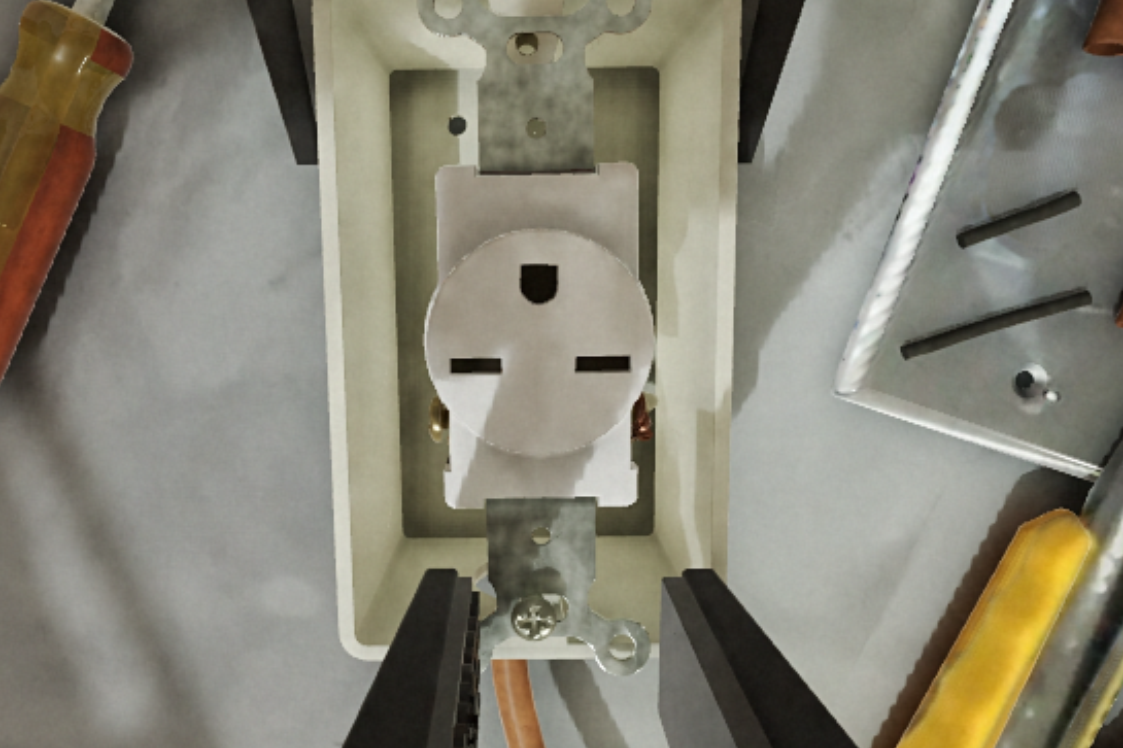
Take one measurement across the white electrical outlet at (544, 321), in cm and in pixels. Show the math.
Actual span ≈ 3.2 cm
Opposite edges: (424, 323), (652, 321)
Span in the image = √((652 - 424)² + (323 - 321)²) = 228 px
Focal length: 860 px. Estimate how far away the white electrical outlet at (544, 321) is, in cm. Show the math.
Distance from the camera = focal length × actual span / span in the image = 860 × 3.2 / 228 = 12.1 cm
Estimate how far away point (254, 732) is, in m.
0.190
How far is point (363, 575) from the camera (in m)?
0.141
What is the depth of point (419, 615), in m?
0.102
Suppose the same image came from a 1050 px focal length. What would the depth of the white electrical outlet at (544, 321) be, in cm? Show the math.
Distance from the camera = focal length × actual span / span in the image = 1050 × 3.2 / 228 = 14.7 cm
